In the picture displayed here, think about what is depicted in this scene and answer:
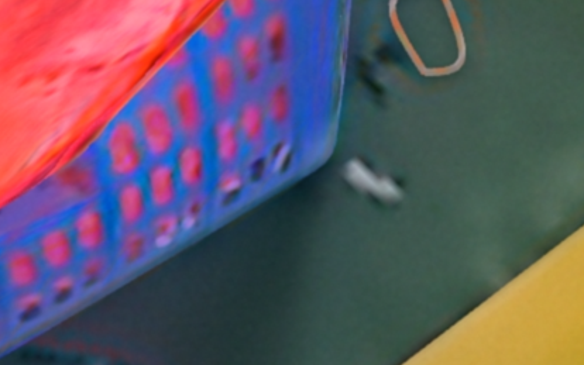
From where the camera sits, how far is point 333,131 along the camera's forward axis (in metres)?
0.538

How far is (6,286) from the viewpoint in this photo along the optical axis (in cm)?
46.7

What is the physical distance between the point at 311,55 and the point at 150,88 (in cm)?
7.8

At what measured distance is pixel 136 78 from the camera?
0.291 m

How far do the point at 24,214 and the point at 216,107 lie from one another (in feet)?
0.262

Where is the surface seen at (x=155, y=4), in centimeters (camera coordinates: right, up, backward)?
(-3.3, 4.4, -29.6)

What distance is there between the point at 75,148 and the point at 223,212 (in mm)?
242

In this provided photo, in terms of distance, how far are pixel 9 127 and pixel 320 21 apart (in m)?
0.193

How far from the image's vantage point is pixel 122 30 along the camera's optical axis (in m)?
0.289

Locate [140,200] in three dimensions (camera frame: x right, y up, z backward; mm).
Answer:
(-59, -7, -475)

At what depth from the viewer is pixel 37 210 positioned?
433 mm

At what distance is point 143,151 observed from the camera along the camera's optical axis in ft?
1.461

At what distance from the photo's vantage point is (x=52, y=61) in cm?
28.1

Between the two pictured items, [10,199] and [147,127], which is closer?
[10,199]

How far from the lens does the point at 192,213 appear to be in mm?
512

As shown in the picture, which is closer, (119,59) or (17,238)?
(119,59)

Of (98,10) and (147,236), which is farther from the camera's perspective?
(147,236)
